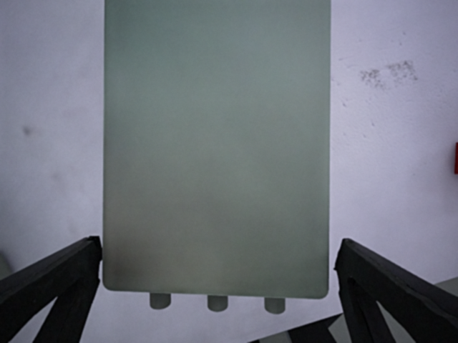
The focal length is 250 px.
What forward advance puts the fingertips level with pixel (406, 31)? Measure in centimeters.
Around 20.6 cm to go.
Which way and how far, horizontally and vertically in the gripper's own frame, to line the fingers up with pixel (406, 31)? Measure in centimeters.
Aligning the claw with pixel (406, 31) in the end effector's frame takes 17.5 cm to the right and 7.4 cm up.
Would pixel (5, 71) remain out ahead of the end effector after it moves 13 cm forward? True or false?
true
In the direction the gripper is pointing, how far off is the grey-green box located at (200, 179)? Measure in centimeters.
0.6 cm from the fingertips.
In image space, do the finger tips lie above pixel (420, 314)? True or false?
True.
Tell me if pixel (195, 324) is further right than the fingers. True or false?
false
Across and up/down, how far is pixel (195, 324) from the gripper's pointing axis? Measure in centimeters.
The gripper should go 2.8 cm to the left and 17.6 cm down.
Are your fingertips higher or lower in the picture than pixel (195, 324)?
The fingertips are higher in the picture.
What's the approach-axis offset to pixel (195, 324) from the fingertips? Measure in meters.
Estimated 0.074 m.
